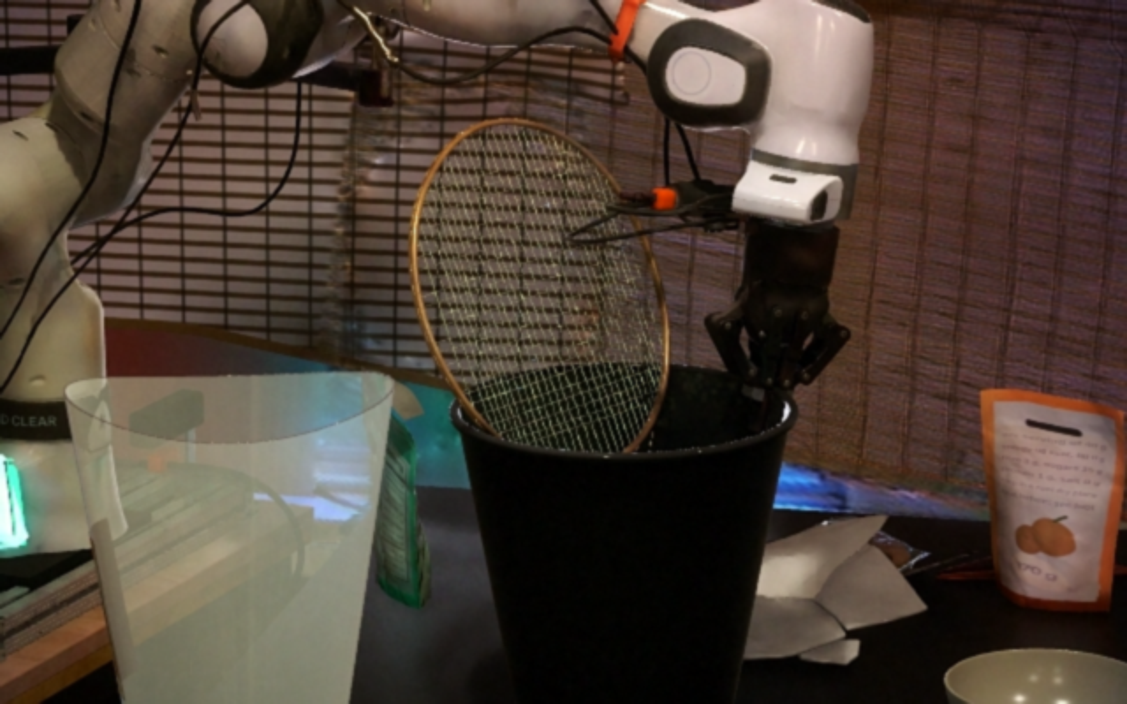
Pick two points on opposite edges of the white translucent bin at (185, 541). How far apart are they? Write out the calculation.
Actual span ~ 21.3 cm
Edge pixels: (90, 537), (372, 537)
Span in pixels = 372 - 90 = 282 px
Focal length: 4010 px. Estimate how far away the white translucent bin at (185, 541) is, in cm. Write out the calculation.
Depth = focal length * actual span / span in pixels = 4010 * 21.3 / 282 = 302.9 cm
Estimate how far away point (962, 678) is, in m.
3.238
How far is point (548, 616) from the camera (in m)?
3.157
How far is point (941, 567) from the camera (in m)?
3.691
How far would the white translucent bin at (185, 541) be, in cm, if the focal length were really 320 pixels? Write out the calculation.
Depth = focal length * actual span / span in pixels = 320 * 21.3 / 282 = 24.2 cm
